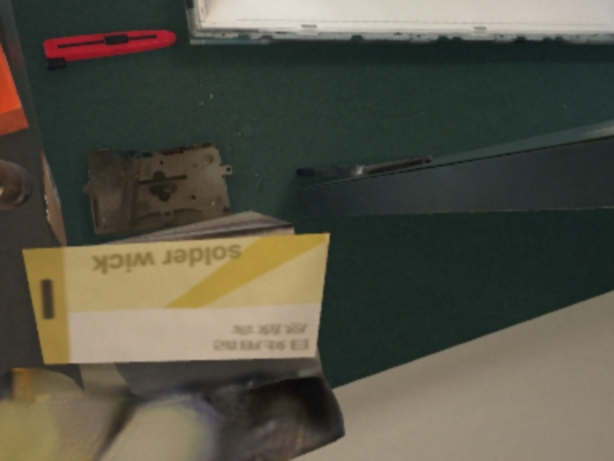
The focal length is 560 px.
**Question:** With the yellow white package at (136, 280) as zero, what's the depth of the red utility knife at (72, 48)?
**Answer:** The depth gap between the yellow white package at (136, 280) and the farther red utility knife at (72, 48) is 17.1 cm.

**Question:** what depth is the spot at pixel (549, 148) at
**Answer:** The range from the camera to the spot at pixel (549, 148) is 27.1 cm.

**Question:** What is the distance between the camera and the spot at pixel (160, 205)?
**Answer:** From the viewpoint of this photo, the spot at pixel (160, 205) is 54.1 cm away.

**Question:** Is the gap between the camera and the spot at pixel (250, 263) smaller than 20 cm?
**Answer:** no

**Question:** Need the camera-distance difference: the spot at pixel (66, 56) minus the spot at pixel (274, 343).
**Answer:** Measured from the camera, the spot at pixel (66, 56) sits behind the spot at pixel (274, 343) by 13.9 cm.

